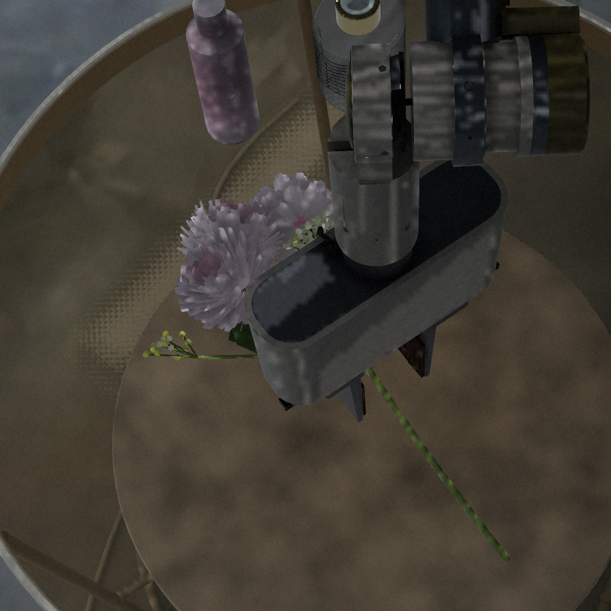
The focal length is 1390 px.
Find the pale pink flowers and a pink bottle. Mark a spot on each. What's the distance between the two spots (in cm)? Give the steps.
Pale pink flowers: at (222, 237), depth: about 90.6 cm
Pink bottle: at (221, 57), depth: about 94.5 cm
Difference across the image: about 12.5 cm
Depth difference = 94.5 - 90.6 = 3.9 cm
Total distance = sqrt(difference across the image^2 + depth difference^2) = sqrt(12.5^2 + 3.9^2) = 13.1 cm
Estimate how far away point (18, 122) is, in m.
1.650
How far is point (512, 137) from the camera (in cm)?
58.3
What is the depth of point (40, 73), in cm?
167.6
